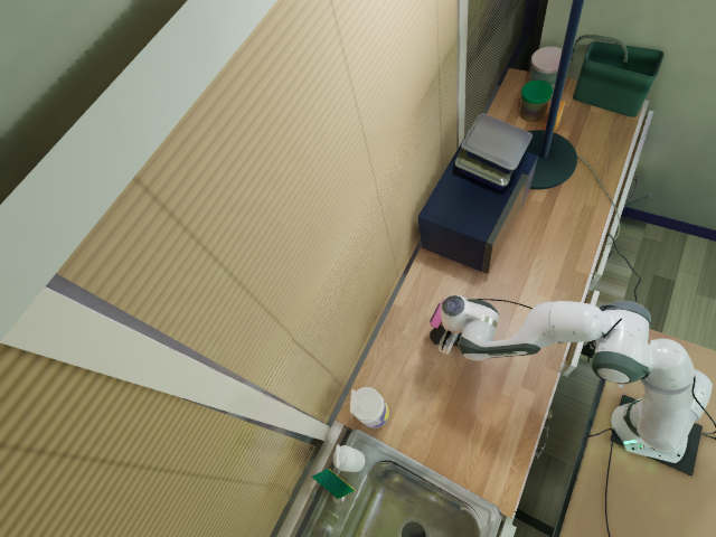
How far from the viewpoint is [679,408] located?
113.0 centimetres

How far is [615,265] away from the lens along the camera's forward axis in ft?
8.489

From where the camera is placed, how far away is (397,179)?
55.71 inches

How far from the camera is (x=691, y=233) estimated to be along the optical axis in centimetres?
257.3

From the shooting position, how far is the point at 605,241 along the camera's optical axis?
5.891 ft

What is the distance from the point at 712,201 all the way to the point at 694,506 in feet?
5.416

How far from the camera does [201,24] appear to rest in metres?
0.534

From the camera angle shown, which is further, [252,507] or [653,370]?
[252,507]

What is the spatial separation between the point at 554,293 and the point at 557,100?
70.9 cm

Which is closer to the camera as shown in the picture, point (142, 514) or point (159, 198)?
point (159, 198)

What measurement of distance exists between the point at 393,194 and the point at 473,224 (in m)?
0.344

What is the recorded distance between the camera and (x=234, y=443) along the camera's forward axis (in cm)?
103.7

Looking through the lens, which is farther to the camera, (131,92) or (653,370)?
(653,370)

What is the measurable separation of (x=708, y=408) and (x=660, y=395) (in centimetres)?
61.4

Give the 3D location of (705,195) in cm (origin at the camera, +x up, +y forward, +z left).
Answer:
(38.3, 231.6, -181.5)

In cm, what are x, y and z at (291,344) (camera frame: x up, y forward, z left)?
(-19.4, 113.9, 17.1)

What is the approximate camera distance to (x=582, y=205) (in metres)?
1.799
